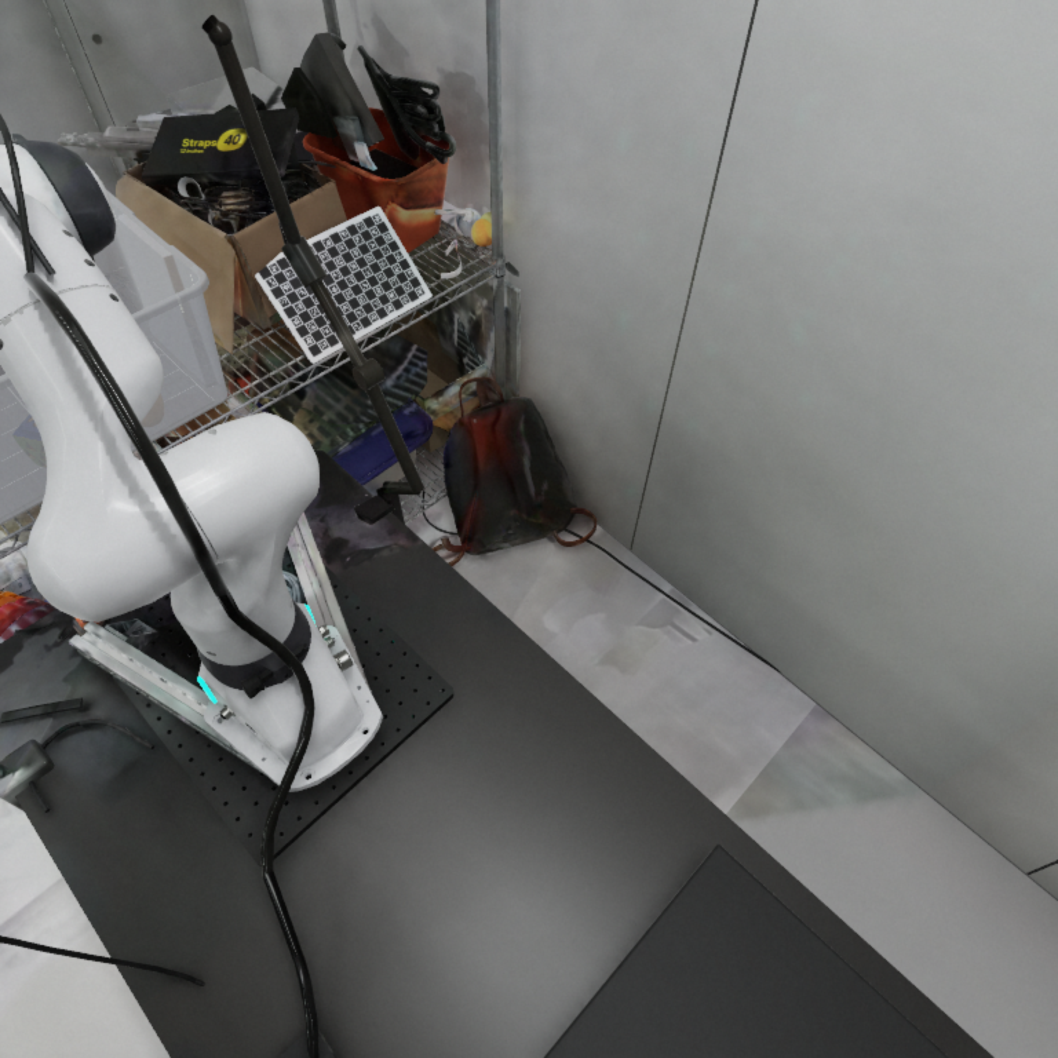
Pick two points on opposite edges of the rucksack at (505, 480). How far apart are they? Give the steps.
Real size ≈ 44.7 cm
Opposite edges: (489, 377), (516, 545)
Apparent size = √((516 - 489)² + (545 - 377)²) = 170 px
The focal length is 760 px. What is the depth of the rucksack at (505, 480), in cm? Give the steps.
Distance = focal length × real size / apparent size = 760 × 44.7 / 170 = 199.8 cm
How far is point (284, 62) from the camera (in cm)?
201.2
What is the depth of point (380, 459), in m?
1.803
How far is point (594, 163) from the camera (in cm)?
140.0
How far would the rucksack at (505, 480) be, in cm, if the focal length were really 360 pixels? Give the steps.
Distance = focal length × real size / apparent size = 360 × 44.7 / 170 = 94.7 cm
